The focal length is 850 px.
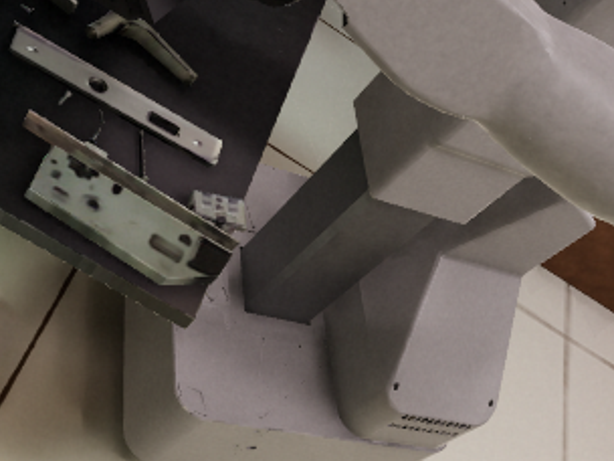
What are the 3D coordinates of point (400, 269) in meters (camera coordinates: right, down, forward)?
(0.140, 0.060, 1.298)

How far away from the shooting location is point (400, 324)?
1258 mm

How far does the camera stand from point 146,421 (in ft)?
4.056

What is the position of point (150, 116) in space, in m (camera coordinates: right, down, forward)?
(-0.128, -0.093, 0.690)

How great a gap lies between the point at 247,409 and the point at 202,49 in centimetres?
61.5

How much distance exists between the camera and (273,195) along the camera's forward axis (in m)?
1.486

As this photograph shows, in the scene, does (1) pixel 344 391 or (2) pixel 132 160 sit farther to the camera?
(1) pixel 344 391

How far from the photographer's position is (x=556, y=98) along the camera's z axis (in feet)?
1.937

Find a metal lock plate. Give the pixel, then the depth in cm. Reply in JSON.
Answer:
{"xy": [71, 63], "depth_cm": 66.2}

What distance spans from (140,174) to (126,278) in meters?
0.092

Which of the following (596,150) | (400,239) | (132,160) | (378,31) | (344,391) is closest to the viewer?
(378,31)

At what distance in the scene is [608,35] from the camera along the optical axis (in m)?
0.861

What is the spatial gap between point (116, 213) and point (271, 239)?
701mm

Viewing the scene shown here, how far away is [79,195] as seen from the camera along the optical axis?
0.587 meters

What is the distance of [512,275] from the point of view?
1.337 meters

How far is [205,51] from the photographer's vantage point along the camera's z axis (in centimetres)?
77.1

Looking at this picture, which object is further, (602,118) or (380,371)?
(380,371)

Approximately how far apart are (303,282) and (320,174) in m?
0.163
